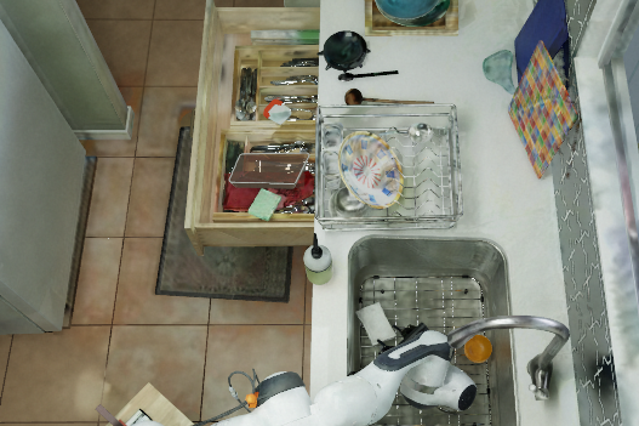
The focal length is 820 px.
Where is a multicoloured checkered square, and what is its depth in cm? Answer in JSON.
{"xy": [553, 115], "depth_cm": 207.4}
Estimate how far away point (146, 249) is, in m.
3.118
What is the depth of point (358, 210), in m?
2.119
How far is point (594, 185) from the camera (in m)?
1.853
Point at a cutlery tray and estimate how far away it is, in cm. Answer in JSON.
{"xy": [261, 61], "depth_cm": 259.0}
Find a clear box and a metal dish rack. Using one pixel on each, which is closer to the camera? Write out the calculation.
Clear box: pixel (270, 165), depth ≈ 233.7 cm
Metal dish rack: pixel (318, 204), depth ≈ 210.0 cm
Comparison: 210.0 < 233.7
Answer: metal dish rack
